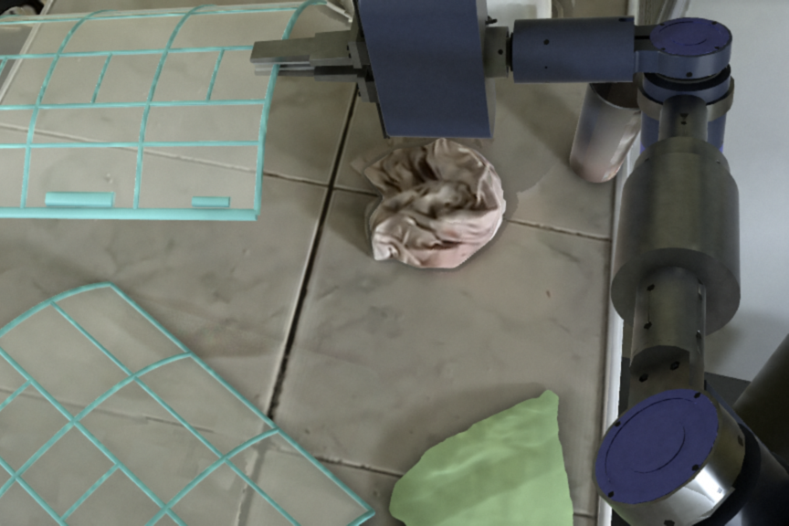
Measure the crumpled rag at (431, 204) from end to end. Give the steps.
Real size ≈ 11.2 cm
Opposite edges: (375, 210), (502, 197)
Size in the image = √((502 − 375)² + (210 − 197)²) = 128 px
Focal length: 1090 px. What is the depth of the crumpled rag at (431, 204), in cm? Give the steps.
Distance from the camera = focal length × real size ÷ size in the image = 1090 × 11.2 ÷ 128 = 95.4 cm
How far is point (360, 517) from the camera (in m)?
0.803
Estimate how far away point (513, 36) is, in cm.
77.5
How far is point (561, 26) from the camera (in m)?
0.770
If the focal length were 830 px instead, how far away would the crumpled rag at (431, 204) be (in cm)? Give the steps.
Distance from the camera = focal length × real size ÷ size in the image = 830 × 11.2 ÷ 128 = 72.6 cm
